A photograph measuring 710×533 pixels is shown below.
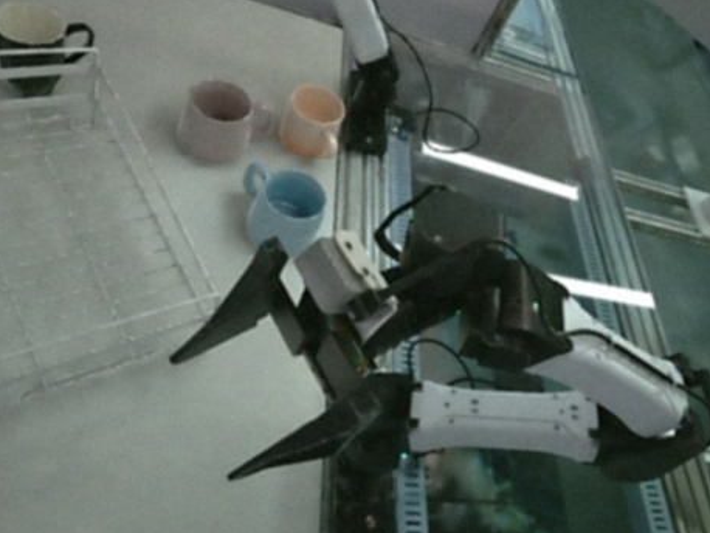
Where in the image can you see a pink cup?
(323,109)

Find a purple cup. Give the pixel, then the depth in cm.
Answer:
[206, 137], 95.4 cm

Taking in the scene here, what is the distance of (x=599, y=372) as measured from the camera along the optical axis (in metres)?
0.54

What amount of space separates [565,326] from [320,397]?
415 millimetres

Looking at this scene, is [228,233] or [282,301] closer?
[282,301]

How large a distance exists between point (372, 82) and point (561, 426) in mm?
634

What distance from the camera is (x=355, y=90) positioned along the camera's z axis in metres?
1.16

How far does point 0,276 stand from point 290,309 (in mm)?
490

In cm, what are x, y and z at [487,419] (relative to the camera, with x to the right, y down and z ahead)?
(13.9, 15.7, 66.6)

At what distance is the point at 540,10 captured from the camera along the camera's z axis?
1.64 metres

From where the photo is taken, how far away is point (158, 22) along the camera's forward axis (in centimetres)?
113.4

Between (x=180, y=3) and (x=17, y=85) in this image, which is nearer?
(x=17, y=85)

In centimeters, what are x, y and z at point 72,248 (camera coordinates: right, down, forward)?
(-34.8, -2.5, 86.1)

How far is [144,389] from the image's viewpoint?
0.79 metres

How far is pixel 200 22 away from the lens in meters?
1.17

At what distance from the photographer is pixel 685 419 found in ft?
1.85

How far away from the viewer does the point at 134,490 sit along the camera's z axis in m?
0.73

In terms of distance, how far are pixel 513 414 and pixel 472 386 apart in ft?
0.71

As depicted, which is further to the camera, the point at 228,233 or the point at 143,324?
the point at 228,233
